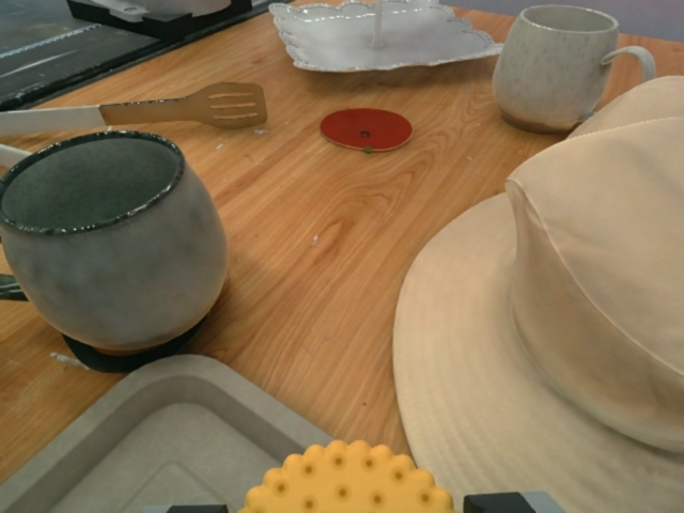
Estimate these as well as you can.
<question>How far do I need to slide sideways to line up with the white mug @ <579, 56>, in inches?</question>
<answer>7.4 inches to the right</answer>
<question>How far do I need to slide sideways to line up with the grey cup @ <118, 258>, in inches?</question>
<answer>3.7 inches to the left</answer>
<question>How far do I need to slide sideways to line up with the red round coaster @ <373, 131>, in inches?</question>
<answer>1.0 inches to the right</answer>
